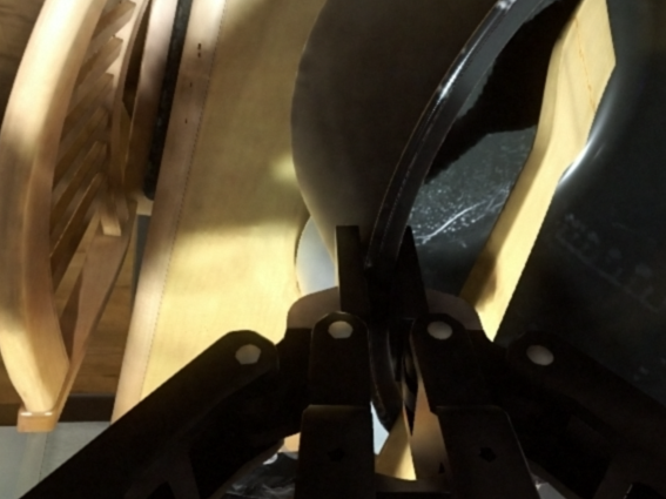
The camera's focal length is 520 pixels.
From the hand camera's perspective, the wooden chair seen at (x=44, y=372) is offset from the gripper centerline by 28.0 cm down.
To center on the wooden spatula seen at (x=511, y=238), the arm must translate right.
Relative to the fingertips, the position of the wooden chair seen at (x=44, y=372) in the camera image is lower.
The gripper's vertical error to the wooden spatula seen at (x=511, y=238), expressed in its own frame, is 1.8 cm down.
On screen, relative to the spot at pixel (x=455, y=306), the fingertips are higher.
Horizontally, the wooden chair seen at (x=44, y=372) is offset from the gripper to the left.
